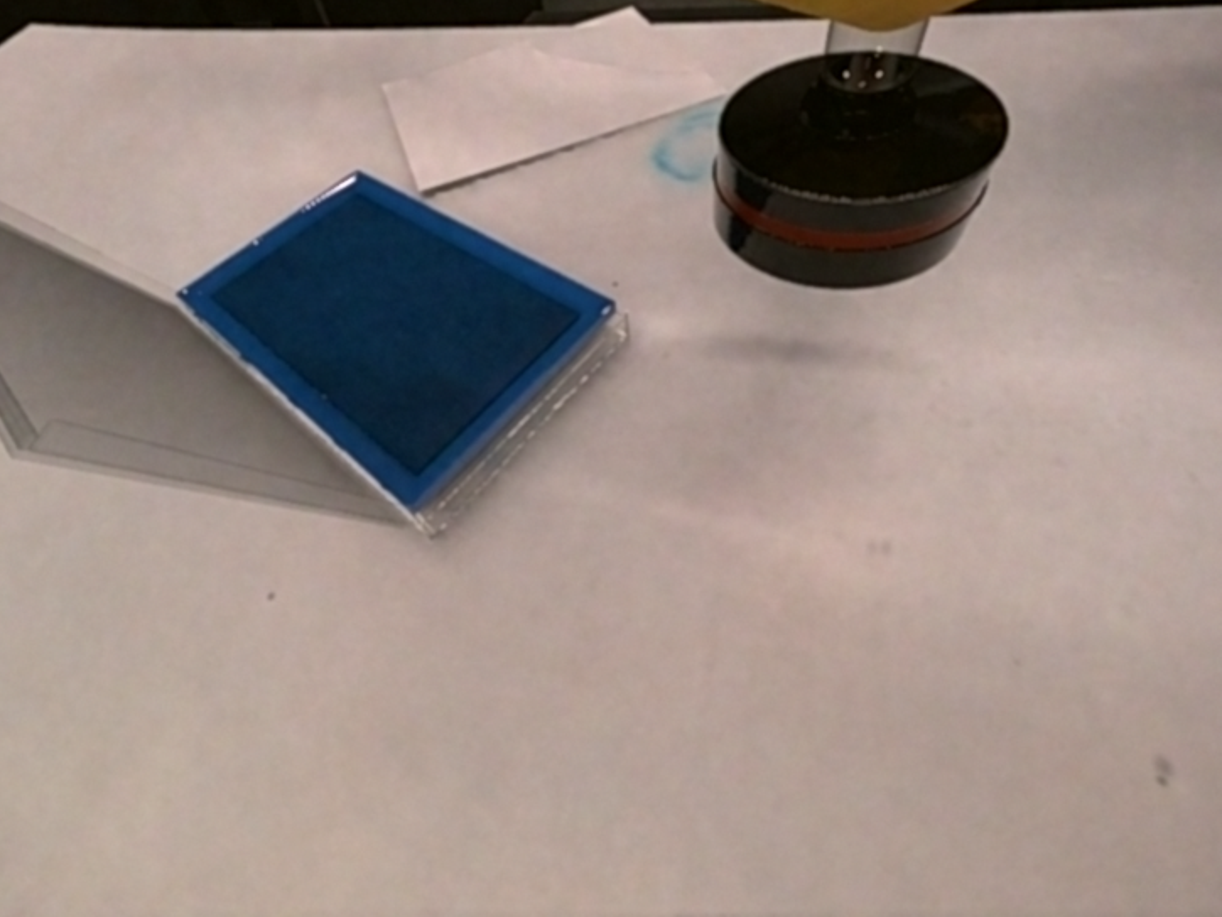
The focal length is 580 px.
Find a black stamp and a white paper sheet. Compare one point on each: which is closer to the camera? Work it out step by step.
Black stamp: pixel (812, 149), depth ≈ 11.1 cm
White paper sheet: pixel (490, 127), depth ≈ 27.0 cm
Comparison: 11.1 < 27.0
Closer to the camera: black stamp
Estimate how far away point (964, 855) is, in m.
0.11
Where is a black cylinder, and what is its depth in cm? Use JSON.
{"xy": [893, 260], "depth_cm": 11.2}
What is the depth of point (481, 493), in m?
0.16
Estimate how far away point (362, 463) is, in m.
0.15
